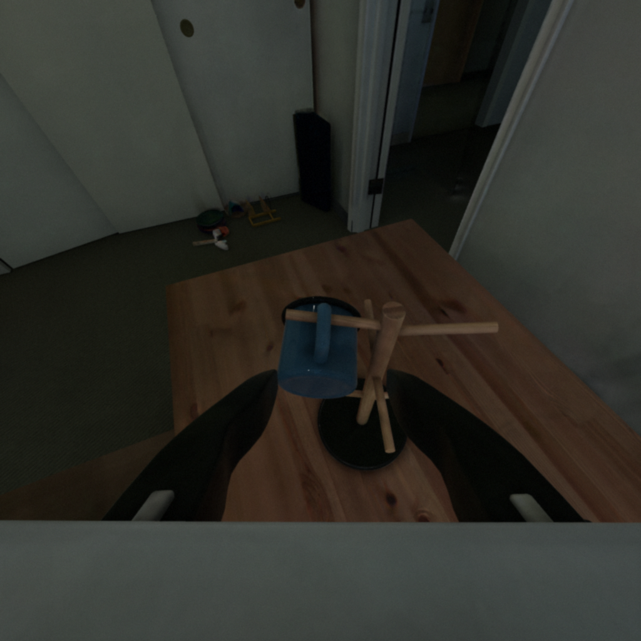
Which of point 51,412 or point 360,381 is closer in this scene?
point 360,381

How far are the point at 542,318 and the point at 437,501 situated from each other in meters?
0.74

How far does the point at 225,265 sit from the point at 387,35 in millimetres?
1458

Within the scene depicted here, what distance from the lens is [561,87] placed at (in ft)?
2.13

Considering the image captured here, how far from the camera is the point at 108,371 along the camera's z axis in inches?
55.48

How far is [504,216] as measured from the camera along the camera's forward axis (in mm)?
883

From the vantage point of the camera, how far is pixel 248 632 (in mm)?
38

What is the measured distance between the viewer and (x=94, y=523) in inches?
2.14

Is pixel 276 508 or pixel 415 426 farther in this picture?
pixel 276 508

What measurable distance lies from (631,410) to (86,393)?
2040 mm

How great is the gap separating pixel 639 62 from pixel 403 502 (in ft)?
3.00

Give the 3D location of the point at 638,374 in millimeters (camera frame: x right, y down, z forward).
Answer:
(782, 133, 680)

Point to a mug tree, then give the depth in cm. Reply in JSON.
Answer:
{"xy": [362, 430], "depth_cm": 46.8}

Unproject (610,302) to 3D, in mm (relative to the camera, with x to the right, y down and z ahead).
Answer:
(721, -44, 690)

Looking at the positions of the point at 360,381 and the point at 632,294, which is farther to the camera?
the point at 632,294

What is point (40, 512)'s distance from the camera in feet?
1.82

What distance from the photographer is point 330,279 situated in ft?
2.34

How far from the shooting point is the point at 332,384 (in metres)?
0.26
